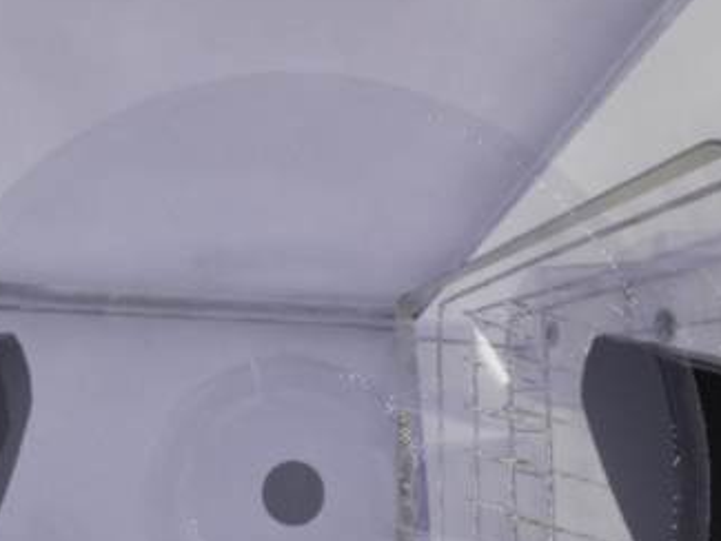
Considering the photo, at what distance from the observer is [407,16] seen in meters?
0.497

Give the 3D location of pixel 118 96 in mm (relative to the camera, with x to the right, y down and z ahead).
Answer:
(-189, -136, 556)

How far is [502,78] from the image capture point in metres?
0.564

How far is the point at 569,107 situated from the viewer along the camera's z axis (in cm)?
60.3

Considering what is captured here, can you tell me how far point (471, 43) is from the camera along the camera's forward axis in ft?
1.725

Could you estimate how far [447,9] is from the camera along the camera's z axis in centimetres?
49.4

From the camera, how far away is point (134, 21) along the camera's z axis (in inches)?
19.04

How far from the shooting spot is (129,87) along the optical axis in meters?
0.547

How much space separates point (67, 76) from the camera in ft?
1.742

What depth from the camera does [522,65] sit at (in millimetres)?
552
